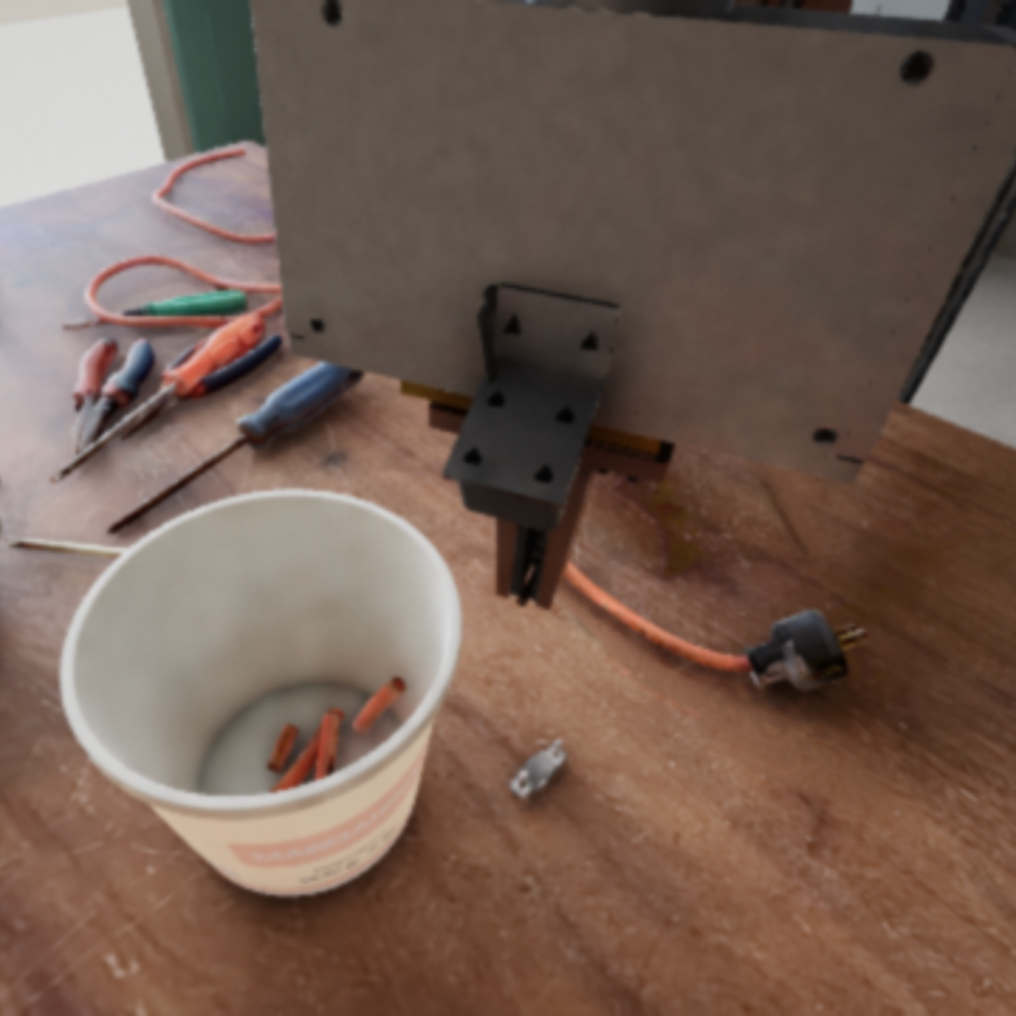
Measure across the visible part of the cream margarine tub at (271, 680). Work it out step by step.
True span ≈ 13.4 cm
Endpoints: (158, 815), (404, 522)
Apparent span = √((404 - 158)² + (815 - 522)²) = 383 px
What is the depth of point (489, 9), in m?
0.136
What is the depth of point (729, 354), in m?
0.156
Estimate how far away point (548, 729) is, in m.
0.362
